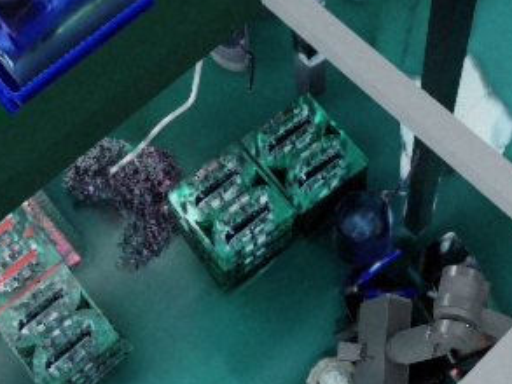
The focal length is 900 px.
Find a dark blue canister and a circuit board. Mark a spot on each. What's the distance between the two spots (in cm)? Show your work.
Dark blue canister: pixel (366, 224), depth ≈ 158.1 cm
Circuit board: pixel (37, 332), depth ≈ 153.5 cm
Gap in the image plane ≈ 59.6 cm
Depth gap = 158.1 − 153.5 = 4.6 cm
Distance = √(gap in the image plane² + depth gap²) = √(59.6² + 4.6²) = 59.8 cm
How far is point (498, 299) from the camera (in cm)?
162.1
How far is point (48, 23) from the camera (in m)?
2.12
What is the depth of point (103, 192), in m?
1.79
